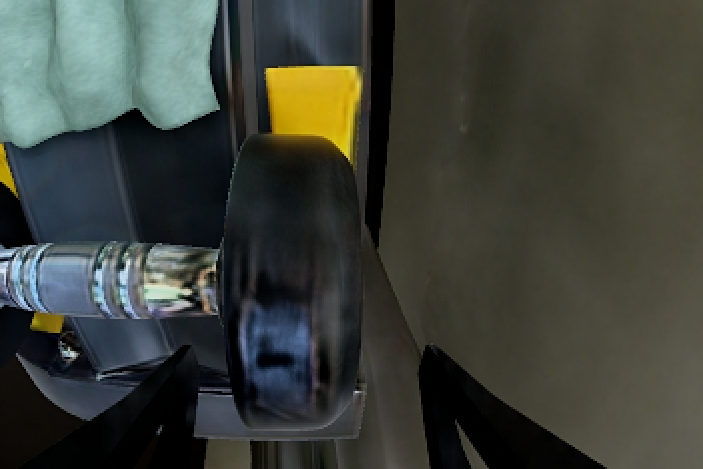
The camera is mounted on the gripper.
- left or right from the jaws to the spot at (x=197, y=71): Left
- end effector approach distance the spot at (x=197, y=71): 66 mm
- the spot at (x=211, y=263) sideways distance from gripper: Left 35 mm
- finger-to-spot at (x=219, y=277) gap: 41 mm
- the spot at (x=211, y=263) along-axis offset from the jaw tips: 31 mm
